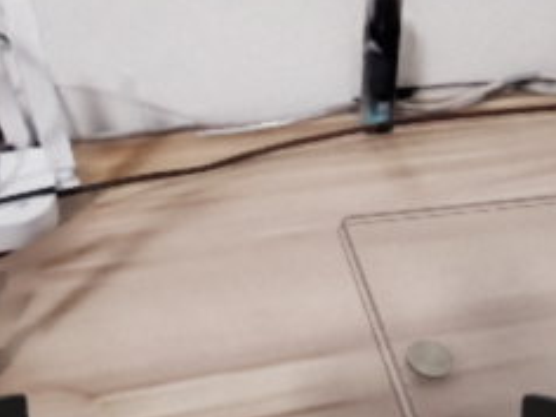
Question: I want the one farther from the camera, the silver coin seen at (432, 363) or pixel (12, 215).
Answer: That's pixel (12, 215).

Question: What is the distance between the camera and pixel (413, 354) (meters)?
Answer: Somewhere near 0.275m.

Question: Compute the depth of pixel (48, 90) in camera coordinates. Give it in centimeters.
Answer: Close to 40.0cm.

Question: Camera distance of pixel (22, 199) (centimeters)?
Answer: Its depth is about 38.0cm.

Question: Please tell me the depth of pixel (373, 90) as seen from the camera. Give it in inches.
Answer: About 19.6in from the camera.

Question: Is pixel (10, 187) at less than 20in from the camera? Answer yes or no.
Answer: Yes

